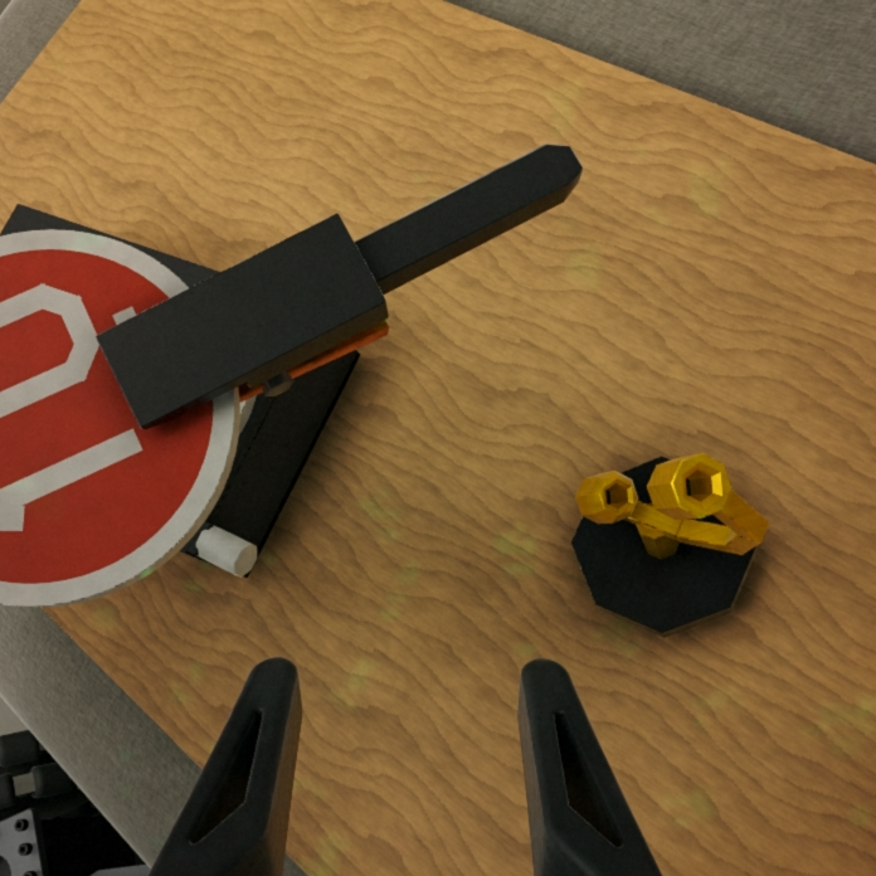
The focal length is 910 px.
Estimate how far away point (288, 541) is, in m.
0.30
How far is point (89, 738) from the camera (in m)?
0.36
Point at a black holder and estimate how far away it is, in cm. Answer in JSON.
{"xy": [326, 308], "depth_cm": 14.4}
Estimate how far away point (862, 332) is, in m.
0.26
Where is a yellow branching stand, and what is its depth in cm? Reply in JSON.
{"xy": [699, 544], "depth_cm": 21.8}
